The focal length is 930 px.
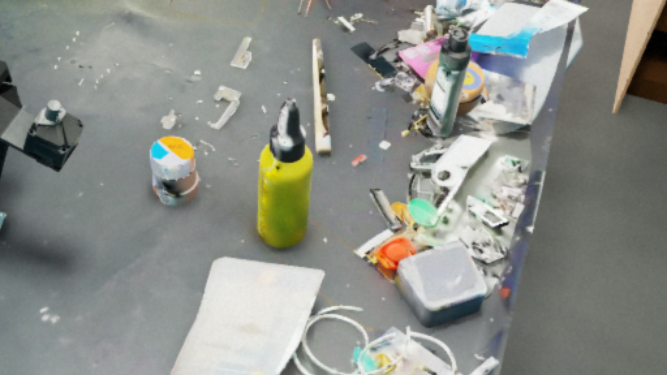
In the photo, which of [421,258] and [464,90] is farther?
[464,90]

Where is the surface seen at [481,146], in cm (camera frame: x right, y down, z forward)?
(11.3, -3.1, 71.4)

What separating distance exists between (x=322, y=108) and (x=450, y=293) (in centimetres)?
19.9

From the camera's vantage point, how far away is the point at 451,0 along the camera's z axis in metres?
0.83

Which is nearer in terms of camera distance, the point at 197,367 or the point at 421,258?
the point at 197,367

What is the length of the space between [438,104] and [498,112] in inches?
2.19

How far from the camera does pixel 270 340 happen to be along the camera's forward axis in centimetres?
57.0

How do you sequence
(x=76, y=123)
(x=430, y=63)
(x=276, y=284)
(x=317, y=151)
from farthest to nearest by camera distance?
(x=430, y=63) > (x=317, y=151) > (x=276, y=284) > (x=76, y=123)

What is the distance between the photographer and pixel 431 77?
749mm

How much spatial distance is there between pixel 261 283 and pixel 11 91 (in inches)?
8.08

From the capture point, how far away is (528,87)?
2.477ft

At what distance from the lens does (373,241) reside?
663 mm

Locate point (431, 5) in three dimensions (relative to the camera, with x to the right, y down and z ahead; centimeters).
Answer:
(8.7, -16.0, 82.9)

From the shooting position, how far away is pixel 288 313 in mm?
582

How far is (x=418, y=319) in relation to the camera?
0.62m

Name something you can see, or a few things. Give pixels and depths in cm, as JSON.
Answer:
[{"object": "dark cylinder", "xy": [457, 55], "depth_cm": 67.3}, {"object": "small grey box", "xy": [444, 283], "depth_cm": 62.0}, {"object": "white sheet", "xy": [267, 333], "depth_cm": 57.4}, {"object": "yellow squeeze bottle", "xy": [279, 211], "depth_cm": 62.3}]

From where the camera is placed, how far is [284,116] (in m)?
0.57

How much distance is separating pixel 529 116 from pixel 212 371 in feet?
1.09
